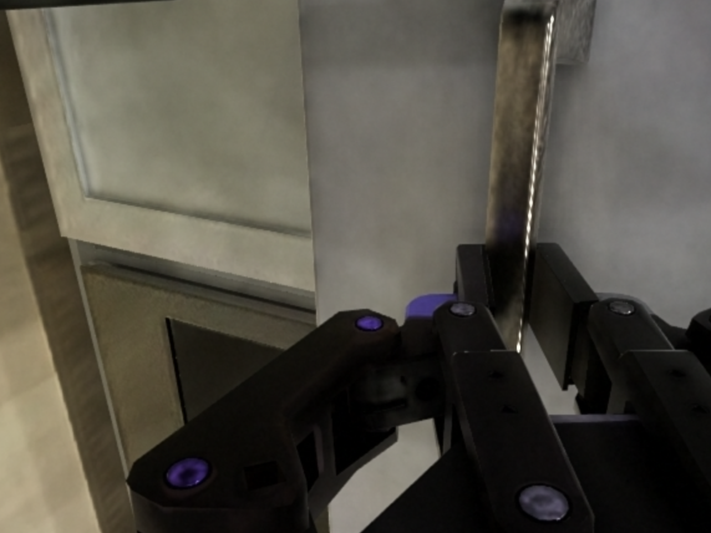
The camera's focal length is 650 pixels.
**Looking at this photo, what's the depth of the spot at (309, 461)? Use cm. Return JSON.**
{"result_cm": 11.1}

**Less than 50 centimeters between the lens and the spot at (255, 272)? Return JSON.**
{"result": false}

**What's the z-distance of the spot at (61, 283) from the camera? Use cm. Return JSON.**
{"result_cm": 98.8}

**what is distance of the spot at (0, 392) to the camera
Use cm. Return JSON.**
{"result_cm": 92.9}

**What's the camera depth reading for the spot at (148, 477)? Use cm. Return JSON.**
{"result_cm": 8.7}

